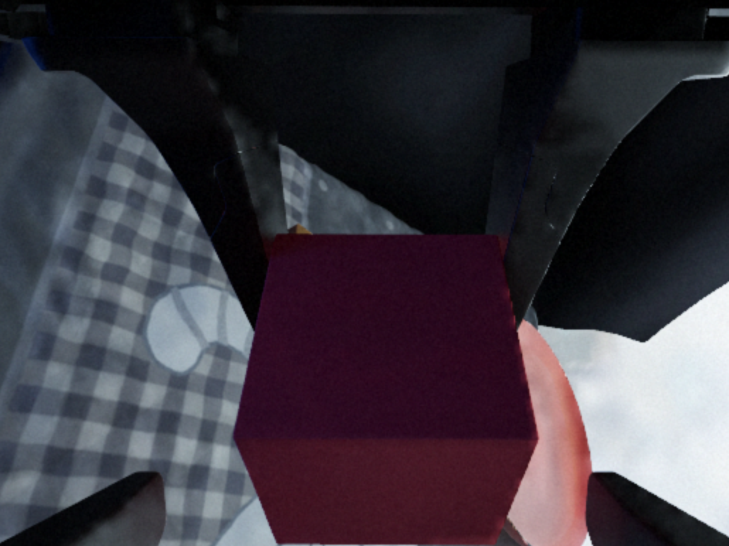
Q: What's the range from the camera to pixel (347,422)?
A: approx. 9.1 centimetres
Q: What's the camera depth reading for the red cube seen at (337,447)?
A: approx. 9.1 centimetres
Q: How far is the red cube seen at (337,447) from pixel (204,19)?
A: approx. 8.3 centimetres
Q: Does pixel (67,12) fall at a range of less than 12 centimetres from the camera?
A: yes
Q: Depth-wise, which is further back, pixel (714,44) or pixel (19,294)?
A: pixel (19,294)
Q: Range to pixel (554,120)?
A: approx. 9.8 centimetres
